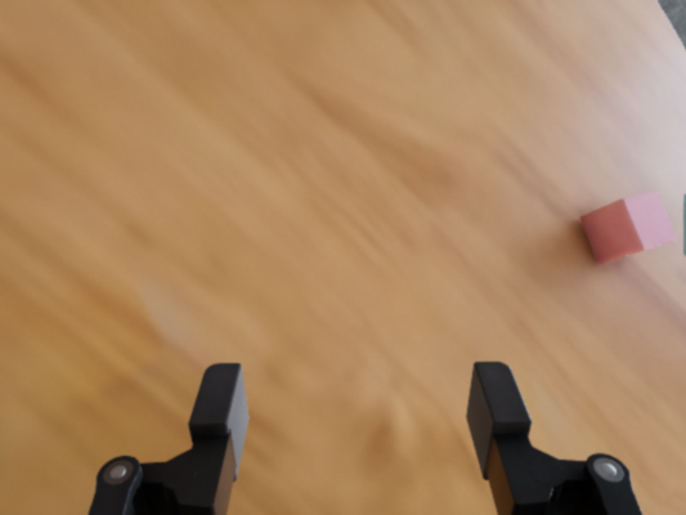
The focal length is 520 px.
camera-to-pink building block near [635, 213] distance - 28.3 cm.
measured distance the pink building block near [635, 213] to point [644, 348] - 7.9 cm.
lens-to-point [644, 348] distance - 30.0 cm.
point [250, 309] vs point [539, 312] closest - Point [250, 309].
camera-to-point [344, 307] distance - 23.7 cm.
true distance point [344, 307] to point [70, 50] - 16.0 cm.
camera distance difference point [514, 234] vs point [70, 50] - 6.5 cm.
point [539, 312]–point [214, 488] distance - 22.3 cm.
